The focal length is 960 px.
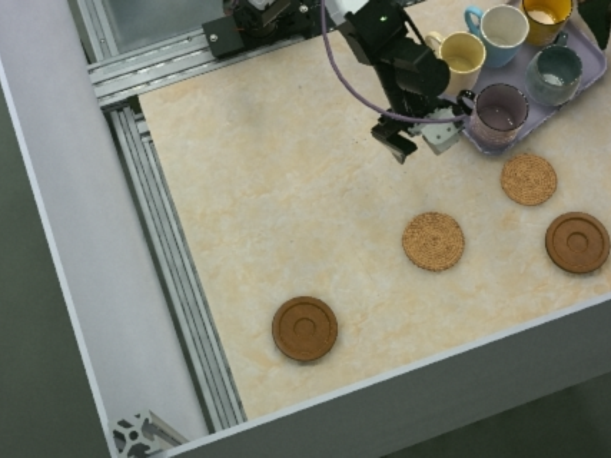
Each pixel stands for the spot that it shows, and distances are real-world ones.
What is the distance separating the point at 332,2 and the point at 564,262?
0.619 m

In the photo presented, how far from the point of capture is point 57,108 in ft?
3.458

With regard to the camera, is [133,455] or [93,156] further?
[93,156]

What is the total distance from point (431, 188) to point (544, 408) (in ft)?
2.919

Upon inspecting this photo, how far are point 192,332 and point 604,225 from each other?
74.2cm

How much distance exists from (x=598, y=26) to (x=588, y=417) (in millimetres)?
1112

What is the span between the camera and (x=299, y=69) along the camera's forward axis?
5.835ft

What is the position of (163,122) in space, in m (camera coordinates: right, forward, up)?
(-0.257, 1.745, 0.193)

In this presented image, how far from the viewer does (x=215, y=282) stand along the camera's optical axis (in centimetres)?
165.5

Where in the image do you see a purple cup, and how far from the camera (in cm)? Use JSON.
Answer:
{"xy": [495, 100], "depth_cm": 172.3}

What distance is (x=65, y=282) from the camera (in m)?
0.707

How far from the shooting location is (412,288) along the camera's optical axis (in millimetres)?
1654

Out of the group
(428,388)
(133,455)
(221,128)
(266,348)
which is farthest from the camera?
(221,128)

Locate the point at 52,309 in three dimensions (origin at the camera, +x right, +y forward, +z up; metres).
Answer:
(-0.637, 2.415, -0.203)

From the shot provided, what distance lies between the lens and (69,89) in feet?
4.168

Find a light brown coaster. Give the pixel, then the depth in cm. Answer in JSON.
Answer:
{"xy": [531, 182], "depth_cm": 170.6}

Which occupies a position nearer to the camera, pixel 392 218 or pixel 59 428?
pixel 392 218

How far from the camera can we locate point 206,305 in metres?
1.665

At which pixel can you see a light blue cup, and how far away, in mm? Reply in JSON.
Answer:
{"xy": [505, 37], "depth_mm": 1773}

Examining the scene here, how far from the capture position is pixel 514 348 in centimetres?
79.4

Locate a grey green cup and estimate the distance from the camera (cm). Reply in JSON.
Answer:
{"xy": [541, 79], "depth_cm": 167.8}
